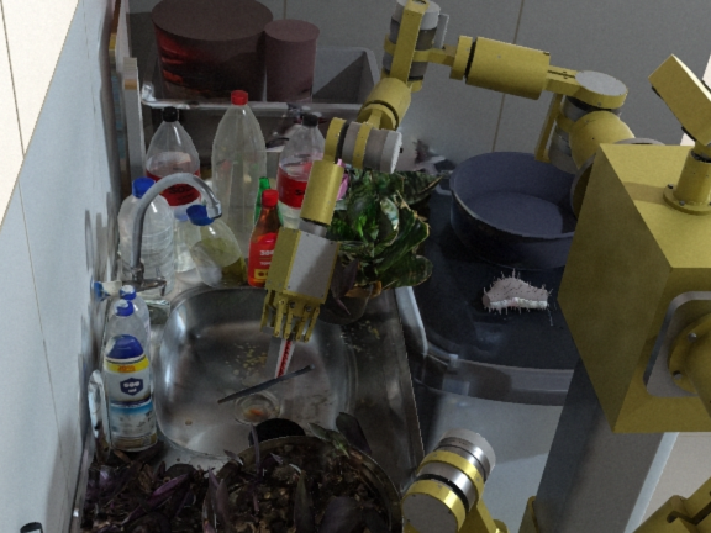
Guess how far the clear bottle @ (214, 252) is from the lens.
a) 6 feet
b) 3 feet
c) 18 feet
d) 10 feet
Answer: a
what depth is the white cleaner bottle @ (138, 410) at
a) 5 feet
b) 3 feet
Answer: a
What's the depth to the dark wavy strip @ (270, 381)?
a) 3 feet
b) 2 feet
c) 1 foot
d) 5 feet
Answer: d
distance from camera to the large plant pot @ (373, 475)?
a) 17 feet
b) 9 feet
c) 4 feet
d) 34 feet
Answer: c
Okay, the point at (653, 412) versus the point at (277, 37): which one's closer to the camera?
a) the point at (653, 412)
b) the point at (277, 37)
Answer: a
How far do you reckon the point at (324, 59) is from the white cleaner bottle @ (138, 410)?
a) 5 feet
b) 3 feet
Answer: b
Which is nearer in depth, the point at (681, 420) or the point at (535, 56)?
a) the point at (681, 420)
b) the point at (535, 56)
Answer: a
Which is farther away in this picture, the point at (681, 273) or the point at (95, 453)?
a) the point at (95, 453)
b) the point at (681, 273)
Answer: a
